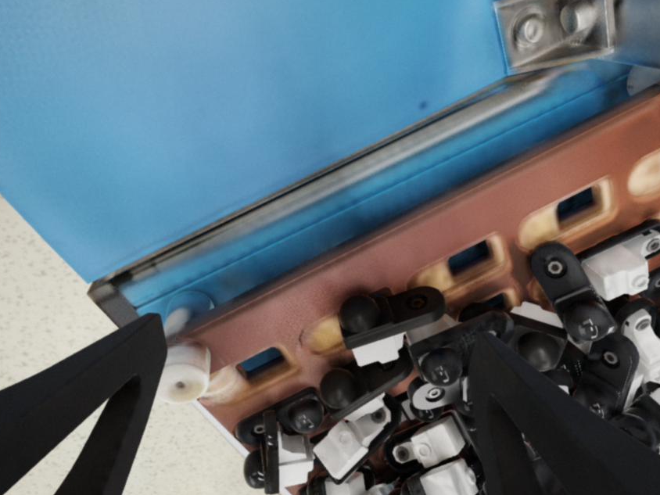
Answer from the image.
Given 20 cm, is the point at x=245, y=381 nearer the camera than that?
nope
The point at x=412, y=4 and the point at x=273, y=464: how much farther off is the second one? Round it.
4 cm
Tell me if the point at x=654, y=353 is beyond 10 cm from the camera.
yep
